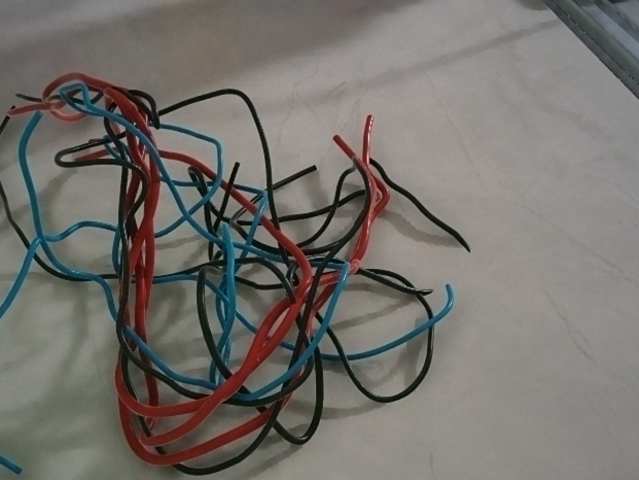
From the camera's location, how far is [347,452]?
229mm

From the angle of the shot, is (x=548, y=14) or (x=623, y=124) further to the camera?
(x=548, y=14)

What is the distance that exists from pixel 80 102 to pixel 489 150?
17.6cm

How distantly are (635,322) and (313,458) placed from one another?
0.12 meters

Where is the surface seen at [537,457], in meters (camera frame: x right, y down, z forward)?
(0.064, 0.064, 0.225)

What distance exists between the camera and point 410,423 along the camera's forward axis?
0.774ft

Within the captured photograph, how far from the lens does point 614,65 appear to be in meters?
0.44

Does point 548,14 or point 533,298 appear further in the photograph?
point 548,14

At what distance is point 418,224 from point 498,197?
0.125 ft

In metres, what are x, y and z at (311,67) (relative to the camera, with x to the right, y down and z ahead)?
(-0.004, -0.093, 0.410)

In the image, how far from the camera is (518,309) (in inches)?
10.61

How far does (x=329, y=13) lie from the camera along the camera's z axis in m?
0.46

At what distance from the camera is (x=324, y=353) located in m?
0.26

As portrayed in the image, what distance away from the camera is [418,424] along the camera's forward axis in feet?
0.77

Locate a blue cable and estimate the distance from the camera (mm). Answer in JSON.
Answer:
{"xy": [221, 295], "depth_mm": 260}

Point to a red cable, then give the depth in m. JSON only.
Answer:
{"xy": [255, 423], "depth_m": 0.220}

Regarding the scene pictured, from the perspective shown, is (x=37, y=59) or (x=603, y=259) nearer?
(x=603, y=259)

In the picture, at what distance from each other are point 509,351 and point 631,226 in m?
0.09

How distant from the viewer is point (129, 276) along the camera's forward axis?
238mm

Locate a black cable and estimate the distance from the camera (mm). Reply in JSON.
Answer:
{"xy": [304, 319], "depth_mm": 225}
